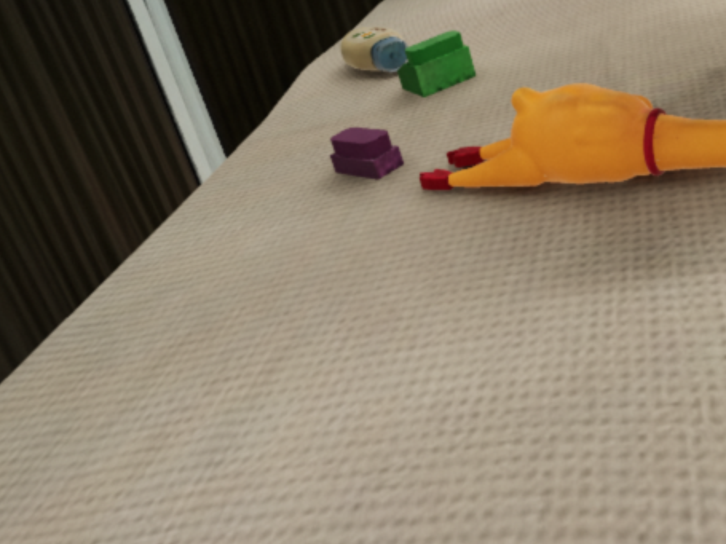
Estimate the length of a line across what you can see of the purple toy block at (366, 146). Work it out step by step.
Physical size ≈ 4.7 cm
Endpoints: (366, 127), (366, 178)
Apparent size = 178 - 127 = 51 px
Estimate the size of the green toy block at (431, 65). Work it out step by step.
Physical size ≈ 8.7 cm
Endpoints: (399, 78), (470, 51)
Apparent size = √((470 - 399)² + (78 - 51)²) = 76 px
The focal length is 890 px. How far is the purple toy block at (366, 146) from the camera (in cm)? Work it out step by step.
Depth = focal length × physical size / apparent size = 890 × 4.7 / 51 = 82.0 cm
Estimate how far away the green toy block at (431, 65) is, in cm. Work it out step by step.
Depth = focal length × physical size / apparent size = 890 × 8.7 / 76 = 101.9 cm
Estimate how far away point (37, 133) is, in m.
1.091
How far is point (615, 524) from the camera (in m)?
0.353
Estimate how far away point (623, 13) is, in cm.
102.1
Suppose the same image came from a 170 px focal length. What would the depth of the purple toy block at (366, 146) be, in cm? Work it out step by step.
Depth = focal length × physical size / apparent size = 170 × 4.7 / 51 = 15.7 cm
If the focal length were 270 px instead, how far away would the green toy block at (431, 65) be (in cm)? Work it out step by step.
Depth = focal length × physical size / apparent size = 270 × 8.7 / 76 = 30.9 cm
